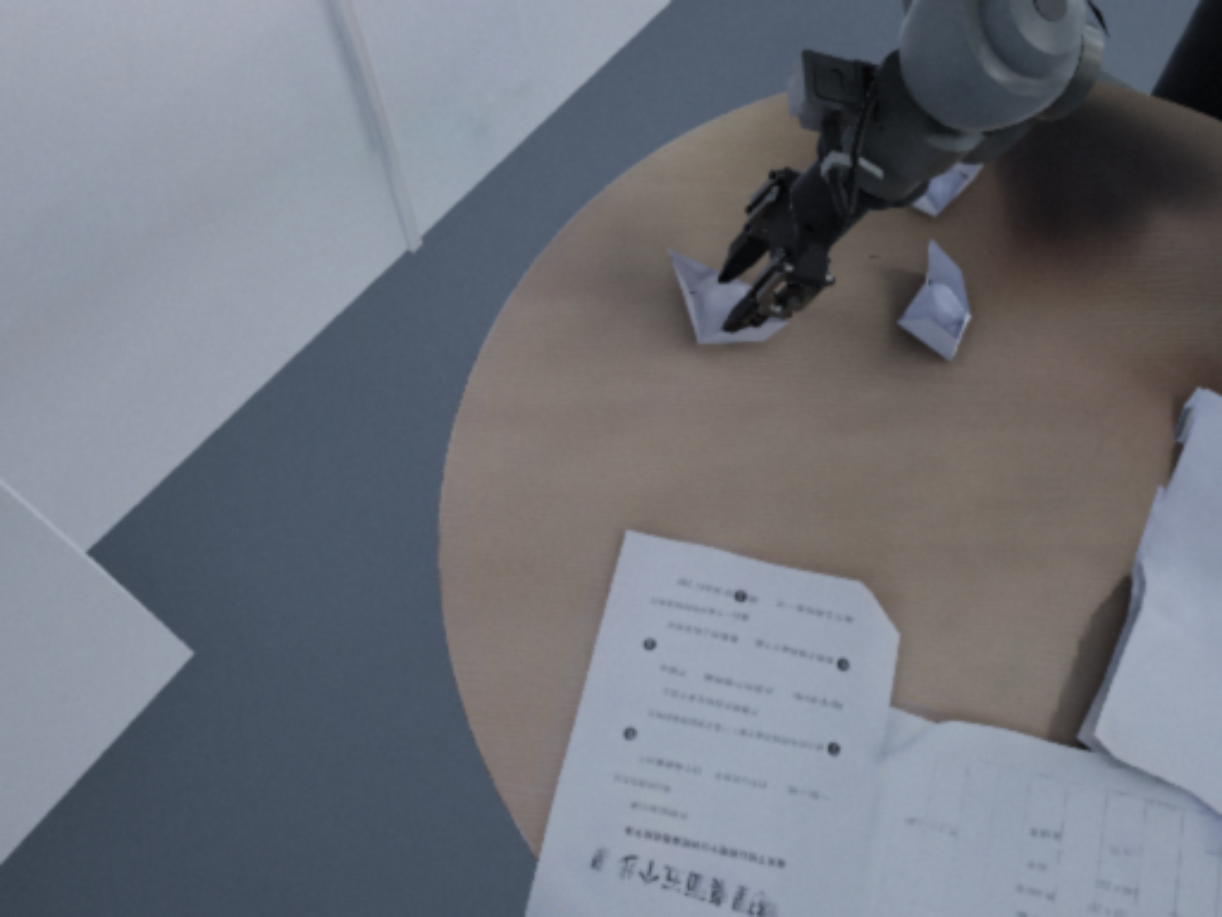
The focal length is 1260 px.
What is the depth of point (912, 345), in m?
0.982
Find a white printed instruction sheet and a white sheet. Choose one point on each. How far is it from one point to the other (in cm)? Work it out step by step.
White printed instruction sheet: at (743, 741), depth ~ 85.5 cm
White sheet: at (898, 729), depth ~ 85.4 cm
Gap in the image plane ~ 10.5 cm
Depth gap = 85.5 - 85.4 = 0.1 cm
Distance = sqrt(gap in the image plane**2 + depth gap**2) = sqrt(10.5**2 + 0.1**2) = 10.5 cm
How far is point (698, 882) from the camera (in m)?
0.816
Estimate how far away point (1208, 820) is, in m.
0.821
